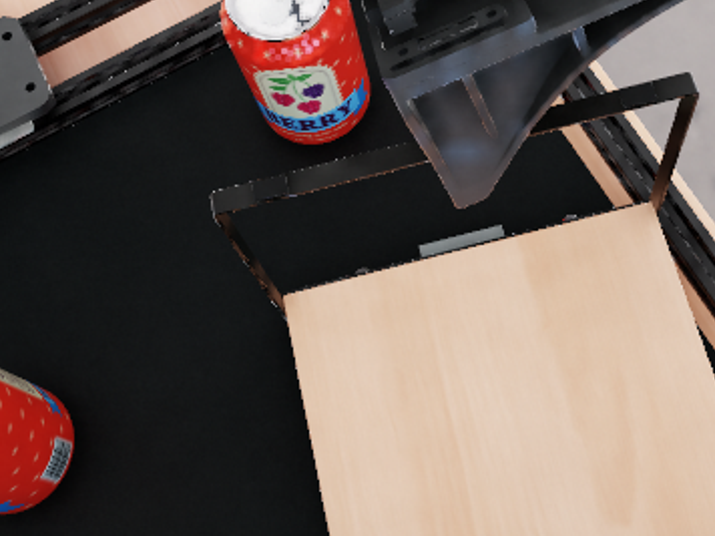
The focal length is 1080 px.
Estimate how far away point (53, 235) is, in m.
0.624
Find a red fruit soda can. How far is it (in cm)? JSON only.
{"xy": [296, 15], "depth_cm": 53.1}
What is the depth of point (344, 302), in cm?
54.9
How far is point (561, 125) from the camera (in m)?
0.431
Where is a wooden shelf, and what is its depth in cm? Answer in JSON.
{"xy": [583, 450], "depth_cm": 51.0}
